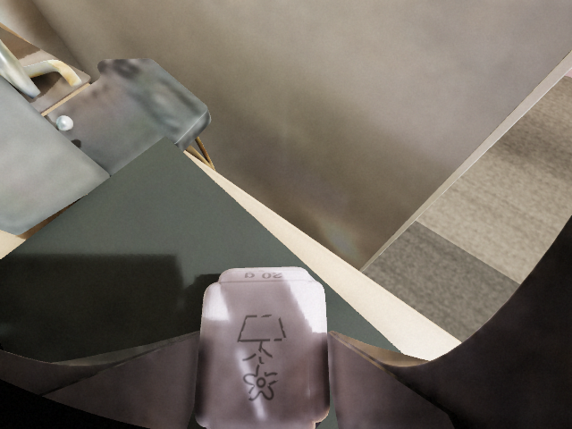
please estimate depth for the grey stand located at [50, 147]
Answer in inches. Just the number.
7.2
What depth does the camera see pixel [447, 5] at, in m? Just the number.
0.161
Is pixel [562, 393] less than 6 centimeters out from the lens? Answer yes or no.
yes
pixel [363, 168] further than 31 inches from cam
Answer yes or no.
no
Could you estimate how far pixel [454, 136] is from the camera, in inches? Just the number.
8.6
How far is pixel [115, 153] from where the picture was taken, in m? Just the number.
0.214
